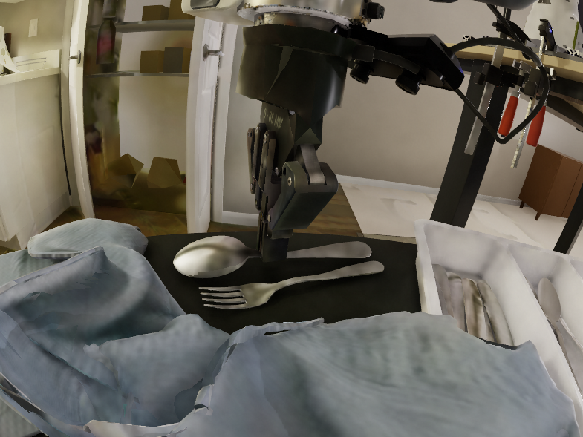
Of point (312, 102) and the spoon near (210, 258), the more remote from the camera is the spoon near (210, 258).
Between point (538, 114) and the knife near (496, 309), the one that comes first in depth is the knife near (496, 309).
The depth of point (131, 229) is 245 millimetres.
Between point (136, 347) and the forks near (251, 297), the more distant from the lens is the forks near (251, 297).
Looking through the camera, point (510, 23) is about 362 millimetres away.
